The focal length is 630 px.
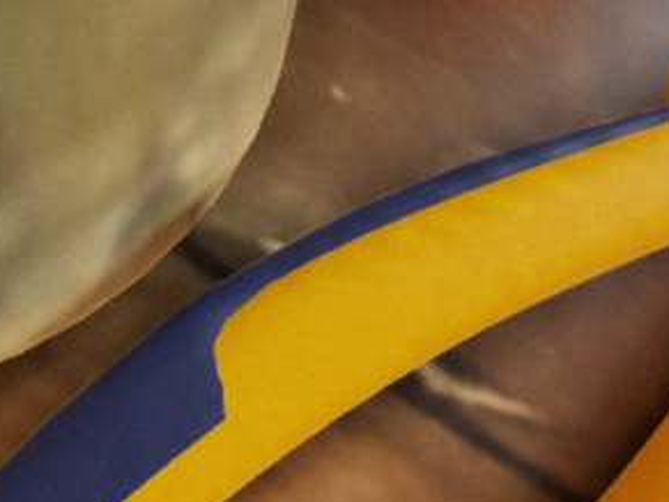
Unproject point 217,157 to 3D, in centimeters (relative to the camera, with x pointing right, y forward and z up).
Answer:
(-1.1, 6.1, 0.9)

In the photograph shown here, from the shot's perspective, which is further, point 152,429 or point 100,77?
point 152,429

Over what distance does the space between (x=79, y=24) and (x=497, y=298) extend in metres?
0.050

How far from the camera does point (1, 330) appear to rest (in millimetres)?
53

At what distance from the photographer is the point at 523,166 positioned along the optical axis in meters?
0.077

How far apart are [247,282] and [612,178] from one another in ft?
0.147

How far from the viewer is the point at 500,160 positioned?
3.04 inches

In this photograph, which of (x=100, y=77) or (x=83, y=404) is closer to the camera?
(x=100, y=77)

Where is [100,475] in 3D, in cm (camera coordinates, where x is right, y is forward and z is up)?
(-2.0, 5.3, -1.9)

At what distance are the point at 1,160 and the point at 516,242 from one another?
0.052 meters

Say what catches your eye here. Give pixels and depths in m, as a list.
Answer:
- yellow handled pliers (329, 330): 0.062 m

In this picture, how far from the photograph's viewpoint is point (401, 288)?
0.065 m

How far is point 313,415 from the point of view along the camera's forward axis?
0.060 metres

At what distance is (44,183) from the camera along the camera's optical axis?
3.9 cm

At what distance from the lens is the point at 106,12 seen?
0.103 feet

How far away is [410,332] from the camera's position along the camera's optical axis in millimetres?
64
